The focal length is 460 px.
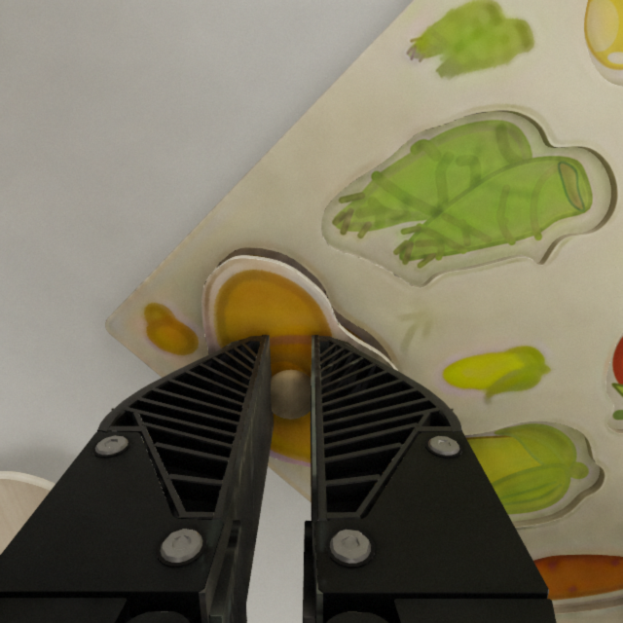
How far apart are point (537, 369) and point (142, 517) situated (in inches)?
4.92

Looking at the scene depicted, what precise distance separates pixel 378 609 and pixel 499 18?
0.126 metres

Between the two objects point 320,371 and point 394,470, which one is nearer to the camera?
point 394,470

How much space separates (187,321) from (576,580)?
0.174 m

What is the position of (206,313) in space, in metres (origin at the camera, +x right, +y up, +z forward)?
(-0.026, -0.001, 0.114)

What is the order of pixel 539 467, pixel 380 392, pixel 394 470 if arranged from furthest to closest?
1. pixel 539 467
2. pixel 380 392
3. pixel 394 470

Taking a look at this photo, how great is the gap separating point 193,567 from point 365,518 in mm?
20

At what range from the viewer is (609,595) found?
176 millimetres

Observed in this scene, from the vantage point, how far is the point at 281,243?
12.8 cm

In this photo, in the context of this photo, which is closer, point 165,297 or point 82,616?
point 82,616

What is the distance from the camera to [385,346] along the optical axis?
139 millimetres

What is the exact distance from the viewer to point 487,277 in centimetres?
13.2

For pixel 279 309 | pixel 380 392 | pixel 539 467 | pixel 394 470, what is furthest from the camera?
pixel 539 467

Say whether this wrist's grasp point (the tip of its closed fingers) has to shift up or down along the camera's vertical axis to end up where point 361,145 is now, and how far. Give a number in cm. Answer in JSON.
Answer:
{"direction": "up", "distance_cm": 6.2}

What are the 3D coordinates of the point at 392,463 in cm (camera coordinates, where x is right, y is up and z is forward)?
(1.2, -2.2, 6.5)

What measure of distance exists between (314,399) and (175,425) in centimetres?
2.4

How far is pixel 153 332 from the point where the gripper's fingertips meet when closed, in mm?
48

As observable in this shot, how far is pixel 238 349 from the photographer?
0.103 metres

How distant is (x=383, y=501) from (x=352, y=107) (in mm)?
96

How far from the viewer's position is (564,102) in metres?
0.117

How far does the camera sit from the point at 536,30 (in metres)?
0.112

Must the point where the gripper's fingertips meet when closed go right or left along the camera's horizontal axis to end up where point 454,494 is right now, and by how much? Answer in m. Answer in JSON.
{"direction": "right", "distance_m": 0.024}

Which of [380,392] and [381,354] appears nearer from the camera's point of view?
[380,392]

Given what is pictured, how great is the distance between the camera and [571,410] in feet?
0.480

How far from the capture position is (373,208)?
12.8 centimetres

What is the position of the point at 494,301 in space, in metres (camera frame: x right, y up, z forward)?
(0.054, 0.003, 0.134)

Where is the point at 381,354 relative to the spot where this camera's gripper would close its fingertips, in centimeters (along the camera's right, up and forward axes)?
(2.3, 0.7, 0.2)
